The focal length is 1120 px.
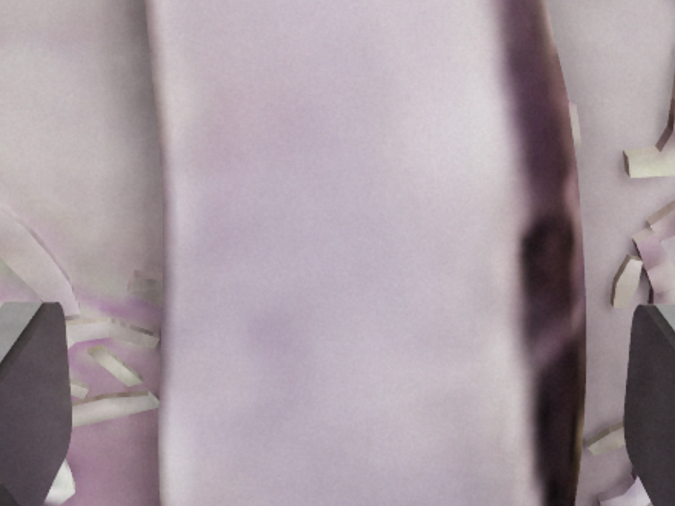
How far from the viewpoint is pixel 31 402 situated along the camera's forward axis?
13.4 cm

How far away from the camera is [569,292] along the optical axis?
0.147 m

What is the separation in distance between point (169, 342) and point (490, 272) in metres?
0.045

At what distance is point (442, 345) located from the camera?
0.151 m

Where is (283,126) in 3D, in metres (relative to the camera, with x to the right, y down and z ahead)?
(-0.007, -0.015, 0.135)

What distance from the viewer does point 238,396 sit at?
0.511 feet

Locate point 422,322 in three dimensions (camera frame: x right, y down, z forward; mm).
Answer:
(11, 9, 149)

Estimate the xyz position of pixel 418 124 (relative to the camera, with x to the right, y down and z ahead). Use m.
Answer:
(0.010, -0.015, 0.135)

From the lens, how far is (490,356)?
0.152 metres

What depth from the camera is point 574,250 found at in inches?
5.73

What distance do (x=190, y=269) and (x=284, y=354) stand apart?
1.8 centimetres

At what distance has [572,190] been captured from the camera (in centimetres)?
14.2

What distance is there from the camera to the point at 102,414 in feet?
0.584

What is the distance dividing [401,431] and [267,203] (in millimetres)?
40

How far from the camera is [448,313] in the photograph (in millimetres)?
149

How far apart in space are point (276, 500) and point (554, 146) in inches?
2.65

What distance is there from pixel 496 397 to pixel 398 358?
0.050ft
